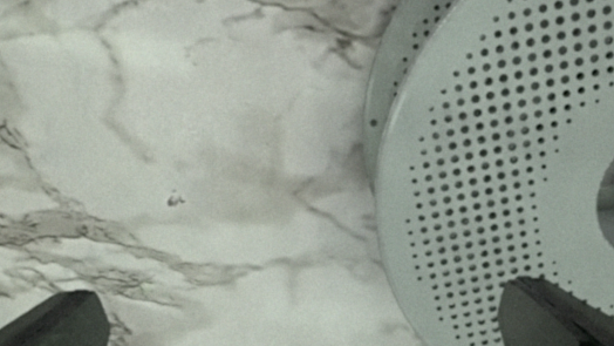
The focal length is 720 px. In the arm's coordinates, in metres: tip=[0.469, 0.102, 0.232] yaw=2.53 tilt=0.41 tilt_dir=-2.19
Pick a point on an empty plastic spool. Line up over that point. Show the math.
Empty plastic spool: pixel (598, 75)
Where the gripper would land: (303, 64)
Gap right in the image ≈ 0.090 m
Gap up in the image ≈ 0.013 m
Image right, in the arm's axes = (cos(yaw), sin(yaw)) = (cos(2.53), sin(2.53)) = (-0.819, 0.574)
Image up, in the arm's axes = (-sin(yaw), cos(yaw)) = (-0.574, -0.819)
Move = gap right × image right + gap up × image up = 0.090 × (-0.819, 0.574) + 0.013 × (-0.574, -0.819) = (-0.081, 0.041) m
New position = tip + move = (0.469, 0.102) + (-0.081, 0.041) = (0.388, 0.143) m
Distance to move = √((-0.081)² + 0.041²) = 0.091 m
Lined up already (within 0.02 m)? 0.091 ≥ 0.02, so no
